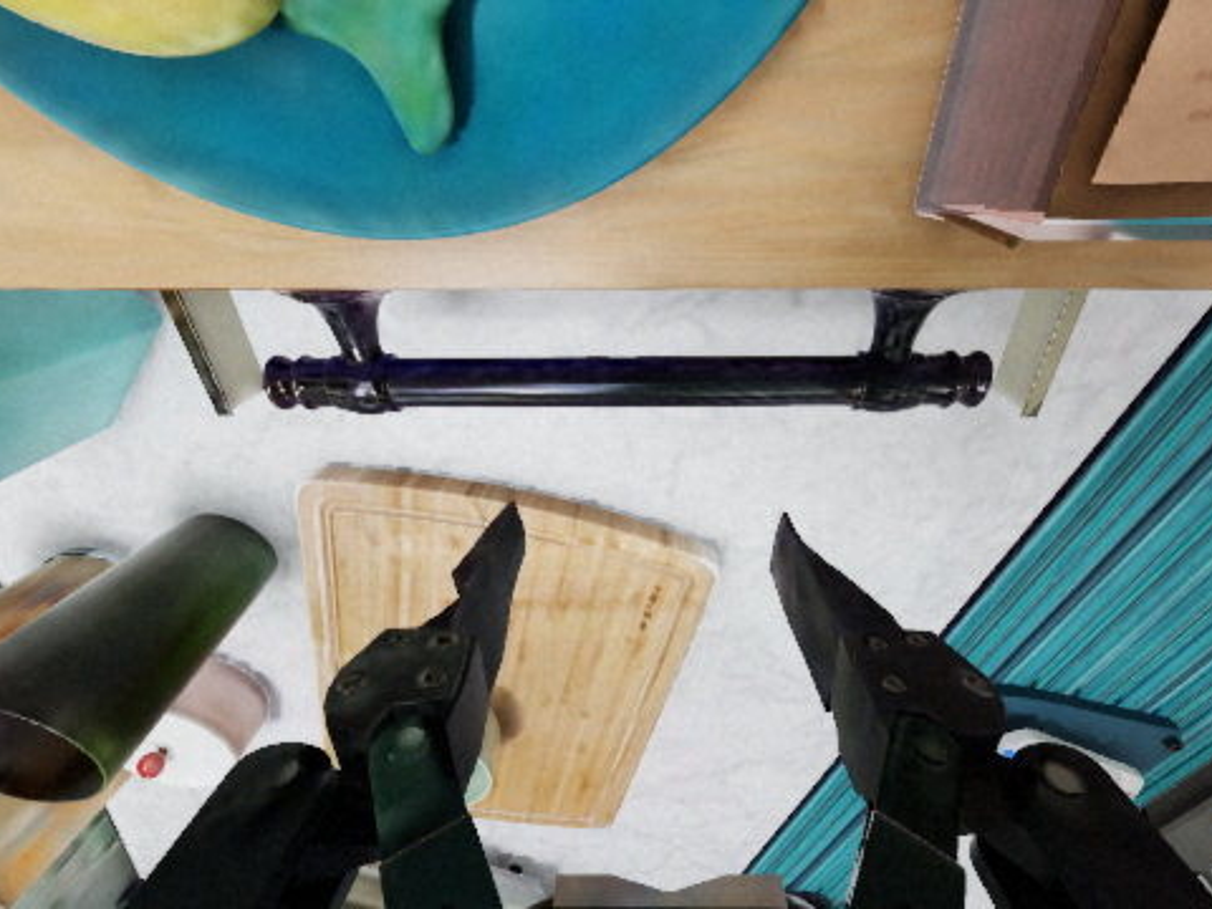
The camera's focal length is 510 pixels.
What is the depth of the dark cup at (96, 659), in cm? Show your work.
True size ≈ 9.3 cm
Edges: (58, 601), (148, 737)
Apparent size = √((148 - 58)² + (737 - 601)²) = 163 px
Distance from the camera = focal length · true size / apparent size = 510 · 9.3 / 163 = 29.1 cm
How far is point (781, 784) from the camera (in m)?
0.552
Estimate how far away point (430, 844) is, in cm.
6.9
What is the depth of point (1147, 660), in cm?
45.4
